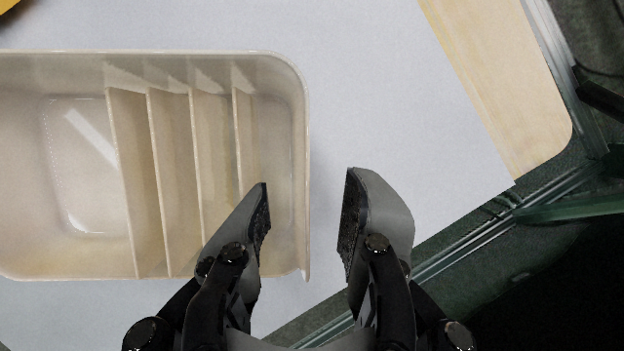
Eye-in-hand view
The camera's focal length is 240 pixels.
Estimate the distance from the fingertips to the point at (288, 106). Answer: 9.5 centimeters.
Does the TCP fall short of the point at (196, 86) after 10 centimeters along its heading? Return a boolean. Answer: False
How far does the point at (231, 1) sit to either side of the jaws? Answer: Left: 5.8 centimeters.
